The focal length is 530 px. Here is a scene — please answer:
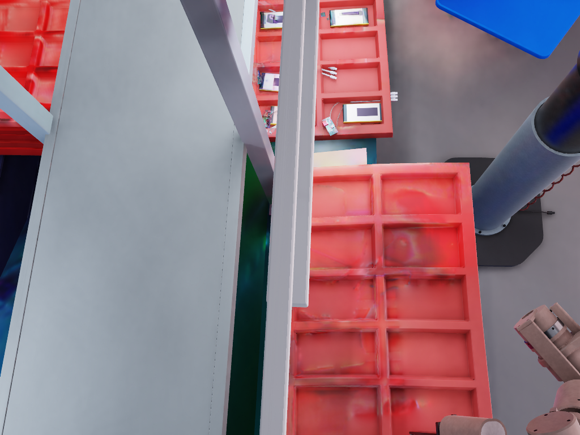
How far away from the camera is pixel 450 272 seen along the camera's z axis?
104.9 centimetres

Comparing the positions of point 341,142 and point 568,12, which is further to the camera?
point 568,12

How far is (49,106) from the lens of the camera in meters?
1.319

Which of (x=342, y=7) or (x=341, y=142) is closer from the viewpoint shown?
(x=341, y=142)

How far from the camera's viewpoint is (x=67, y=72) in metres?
1.080

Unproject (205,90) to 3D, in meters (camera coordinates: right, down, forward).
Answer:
(-0.166, -0.249, 1.045)

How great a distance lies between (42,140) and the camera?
3.511 feet

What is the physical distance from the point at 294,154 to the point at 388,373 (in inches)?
26.29

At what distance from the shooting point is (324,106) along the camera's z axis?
148.9 cm

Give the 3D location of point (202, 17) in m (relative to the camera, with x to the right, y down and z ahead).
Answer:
(-0.104, -0.239, 0.634)

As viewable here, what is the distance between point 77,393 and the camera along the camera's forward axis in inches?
35.57

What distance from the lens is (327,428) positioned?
1002mm

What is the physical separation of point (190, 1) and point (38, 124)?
1.775 feet

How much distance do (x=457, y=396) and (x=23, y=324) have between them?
0.806 metres

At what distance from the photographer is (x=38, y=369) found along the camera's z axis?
91.9cm

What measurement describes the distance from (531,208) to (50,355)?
5.982 ft

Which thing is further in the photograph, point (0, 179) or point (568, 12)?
point (568, 12)

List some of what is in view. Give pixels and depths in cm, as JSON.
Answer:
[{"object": "battery pack", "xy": [346, 18], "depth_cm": 155.3}, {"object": "stacked red tray", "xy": [17, 149], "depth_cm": 146.2}]
